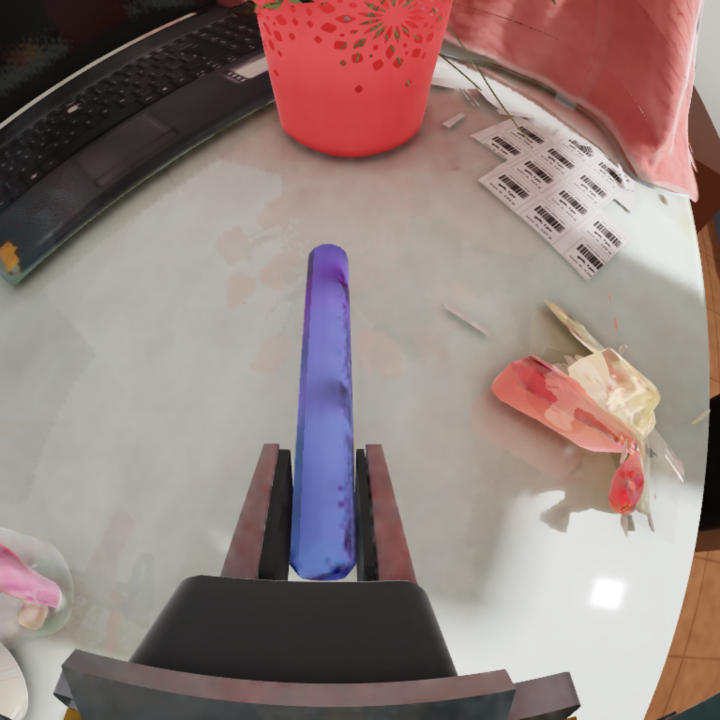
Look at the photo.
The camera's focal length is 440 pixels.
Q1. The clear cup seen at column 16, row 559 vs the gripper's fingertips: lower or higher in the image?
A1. lower

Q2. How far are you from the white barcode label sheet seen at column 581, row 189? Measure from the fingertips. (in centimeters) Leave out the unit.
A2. 34.4

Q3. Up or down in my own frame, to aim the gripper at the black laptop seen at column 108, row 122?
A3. up

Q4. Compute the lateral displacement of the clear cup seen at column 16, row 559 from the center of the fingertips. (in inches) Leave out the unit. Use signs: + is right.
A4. -5.9

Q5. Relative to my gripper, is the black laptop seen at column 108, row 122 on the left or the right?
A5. left

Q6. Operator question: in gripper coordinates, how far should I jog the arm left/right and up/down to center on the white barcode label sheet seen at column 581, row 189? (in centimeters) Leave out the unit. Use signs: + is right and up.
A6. (21.6, 7.8)

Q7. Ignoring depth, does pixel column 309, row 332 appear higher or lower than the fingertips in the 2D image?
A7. higher

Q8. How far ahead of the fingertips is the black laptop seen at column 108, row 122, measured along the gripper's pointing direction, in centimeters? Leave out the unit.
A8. 29.7

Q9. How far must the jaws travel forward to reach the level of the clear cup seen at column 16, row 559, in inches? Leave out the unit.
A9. 0.3

